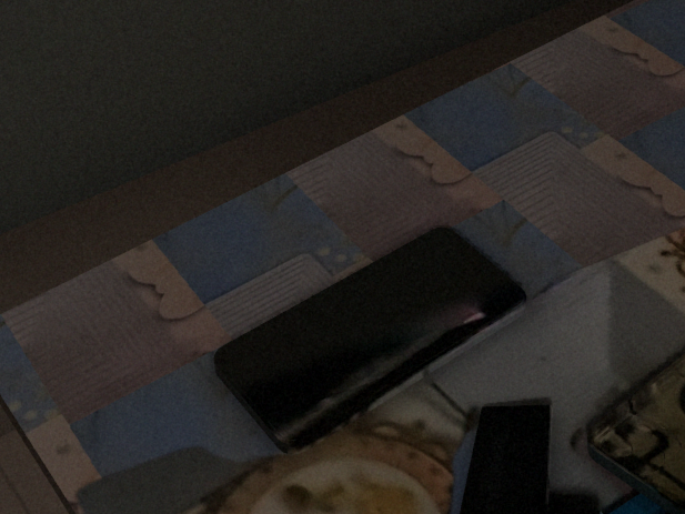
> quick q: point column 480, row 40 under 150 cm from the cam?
no
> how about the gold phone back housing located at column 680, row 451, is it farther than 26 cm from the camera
yes
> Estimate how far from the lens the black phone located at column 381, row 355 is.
roughly 53.3 cm
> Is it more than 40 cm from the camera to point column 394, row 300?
yes
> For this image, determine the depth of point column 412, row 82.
roughly 205.4 cm
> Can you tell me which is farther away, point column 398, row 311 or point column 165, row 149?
point column 165, row 149
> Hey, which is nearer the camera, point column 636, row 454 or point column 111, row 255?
point column 636, row 454
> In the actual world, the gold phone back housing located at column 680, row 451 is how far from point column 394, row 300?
roughly 15.9 cm
